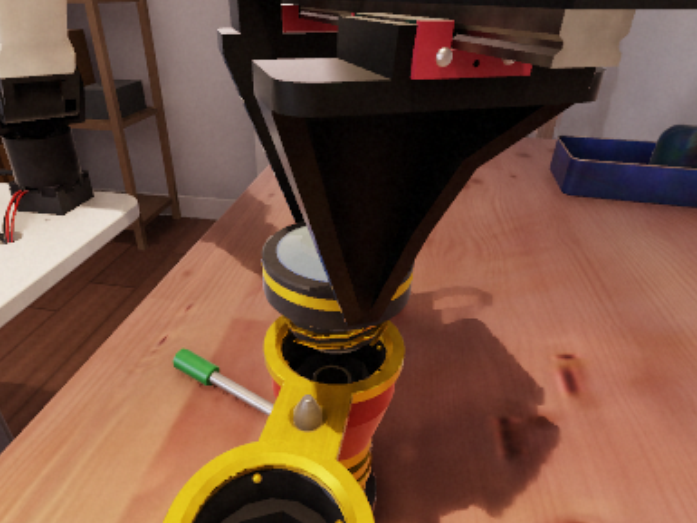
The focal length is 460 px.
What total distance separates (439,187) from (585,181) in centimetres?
53.5

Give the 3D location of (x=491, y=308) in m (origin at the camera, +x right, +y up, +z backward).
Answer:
(0.111, -0.037, -0.369)

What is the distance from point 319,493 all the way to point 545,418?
0.190 m

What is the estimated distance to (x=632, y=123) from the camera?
1.223 m

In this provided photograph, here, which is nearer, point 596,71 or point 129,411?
point 596,71

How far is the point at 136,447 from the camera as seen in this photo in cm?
24.1

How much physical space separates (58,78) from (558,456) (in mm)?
461

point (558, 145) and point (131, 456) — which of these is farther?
point (558, 145)

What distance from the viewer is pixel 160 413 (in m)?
0.262

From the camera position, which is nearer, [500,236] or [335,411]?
[335,411]

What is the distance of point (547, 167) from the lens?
0.673 metres

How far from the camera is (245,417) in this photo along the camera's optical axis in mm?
263

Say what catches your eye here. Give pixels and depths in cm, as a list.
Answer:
- dark blue box [583, 161]: 55.4 cm
- dark rounded case [688, 140]: 52.9 cm

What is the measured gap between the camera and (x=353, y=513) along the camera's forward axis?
0.390ft

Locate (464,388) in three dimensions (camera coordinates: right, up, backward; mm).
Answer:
(72, -80, -293)

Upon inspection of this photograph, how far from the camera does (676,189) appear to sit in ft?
1.804

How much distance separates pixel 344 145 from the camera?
0.329 ft

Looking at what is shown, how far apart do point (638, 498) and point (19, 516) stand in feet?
0.981
